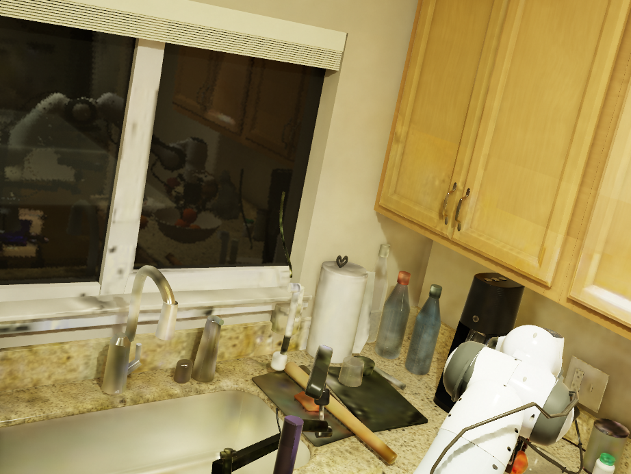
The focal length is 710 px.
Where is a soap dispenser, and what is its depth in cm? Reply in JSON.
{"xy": [208, 357], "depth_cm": 196.5}
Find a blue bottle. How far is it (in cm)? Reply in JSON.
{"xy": [424, 347], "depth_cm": 226.3}
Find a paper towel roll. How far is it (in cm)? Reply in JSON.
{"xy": [341, 300], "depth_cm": 219.7}
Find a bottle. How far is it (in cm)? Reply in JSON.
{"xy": [391, 346], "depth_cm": 234.7}
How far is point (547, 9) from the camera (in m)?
1.785
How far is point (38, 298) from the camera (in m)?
1.806
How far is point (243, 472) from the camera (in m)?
2.003
